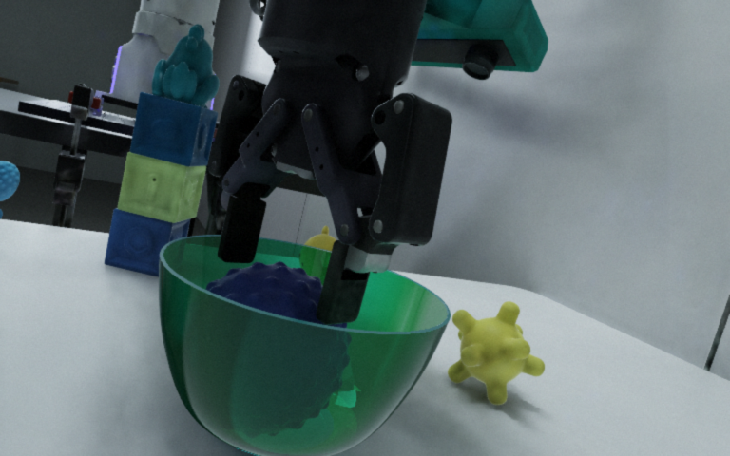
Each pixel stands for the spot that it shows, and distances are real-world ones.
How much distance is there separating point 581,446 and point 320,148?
270 millimetres

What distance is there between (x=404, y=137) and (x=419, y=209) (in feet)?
0.098

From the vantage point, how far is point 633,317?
27.91 inches

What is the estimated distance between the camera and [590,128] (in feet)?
2.694

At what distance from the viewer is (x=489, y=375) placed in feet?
1.166

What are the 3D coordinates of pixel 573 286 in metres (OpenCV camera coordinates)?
(0.345, 0.097, 0.804)

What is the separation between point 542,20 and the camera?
0.956 meters

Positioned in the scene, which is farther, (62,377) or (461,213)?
(461,213)

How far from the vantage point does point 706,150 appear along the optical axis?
65.6cm

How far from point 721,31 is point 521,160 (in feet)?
1.197

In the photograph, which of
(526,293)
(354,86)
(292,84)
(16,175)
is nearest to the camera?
(354,86)

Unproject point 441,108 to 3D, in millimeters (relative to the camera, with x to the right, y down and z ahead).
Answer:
(31, -49, 199)

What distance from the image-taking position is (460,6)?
25.5 centimetres

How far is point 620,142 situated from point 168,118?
2.203 ft

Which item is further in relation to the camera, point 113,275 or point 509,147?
point 509,147

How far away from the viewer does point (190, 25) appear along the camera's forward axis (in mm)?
731

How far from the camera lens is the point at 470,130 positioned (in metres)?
1.097
